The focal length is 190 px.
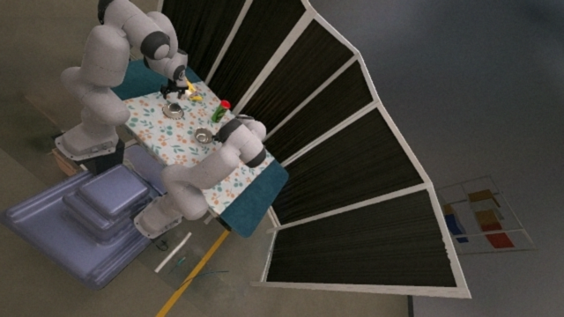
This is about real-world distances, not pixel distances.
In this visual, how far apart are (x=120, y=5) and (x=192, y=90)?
833mm

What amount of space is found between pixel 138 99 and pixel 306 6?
116.0cm

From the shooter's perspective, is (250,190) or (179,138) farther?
(250,190)

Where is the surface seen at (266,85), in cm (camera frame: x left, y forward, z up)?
(12.6, 155.9, 59.6)

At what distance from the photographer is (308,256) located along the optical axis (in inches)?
57.26

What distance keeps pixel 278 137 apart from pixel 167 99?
1047mm

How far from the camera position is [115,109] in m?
0.733

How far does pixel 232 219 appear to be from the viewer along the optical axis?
123.0 cm

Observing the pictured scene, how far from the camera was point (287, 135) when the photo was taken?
189.5 cm

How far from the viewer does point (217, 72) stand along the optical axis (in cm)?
183.8

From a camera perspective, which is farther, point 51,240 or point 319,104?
point 319,104

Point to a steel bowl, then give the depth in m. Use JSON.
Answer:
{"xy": [175, 114], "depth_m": 1.257}

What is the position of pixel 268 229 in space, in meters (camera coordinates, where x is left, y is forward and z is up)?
(0.156, 2.176, -0.812)

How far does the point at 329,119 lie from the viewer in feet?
4.879

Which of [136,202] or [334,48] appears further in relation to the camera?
[334,48]

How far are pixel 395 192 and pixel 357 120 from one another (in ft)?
1.720

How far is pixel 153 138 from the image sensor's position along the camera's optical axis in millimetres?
1141

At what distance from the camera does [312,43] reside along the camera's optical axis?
1.288 metres
